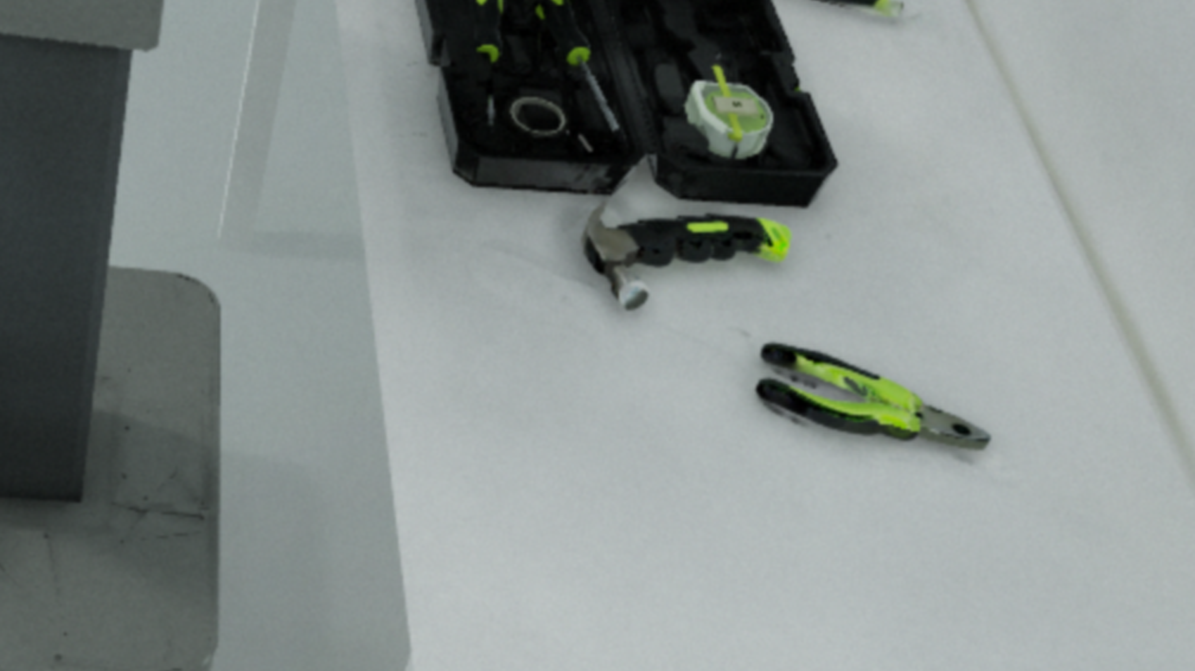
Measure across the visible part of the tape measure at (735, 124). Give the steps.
Physical size ≈ 7.5 cm
Opposite edges: (694, 82), (760, 149)
Apparent size = √((760 - 694)² + (149 - 82)²) = 94 px
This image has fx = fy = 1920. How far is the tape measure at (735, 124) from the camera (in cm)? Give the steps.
Distance = focal length · physical size / apparent size = 1920 · 7.5 / 94 = 153.2 cm
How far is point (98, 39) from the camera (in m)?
1.349
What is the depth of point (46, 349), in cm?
160.0
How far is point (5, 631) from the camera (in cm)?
163.4
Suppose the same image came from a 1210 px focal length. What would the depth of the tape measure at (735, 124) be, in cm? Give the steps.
Distance = focal length · physical size / apparent size = 1210 · 7.5 / 94 = 96.5 cm
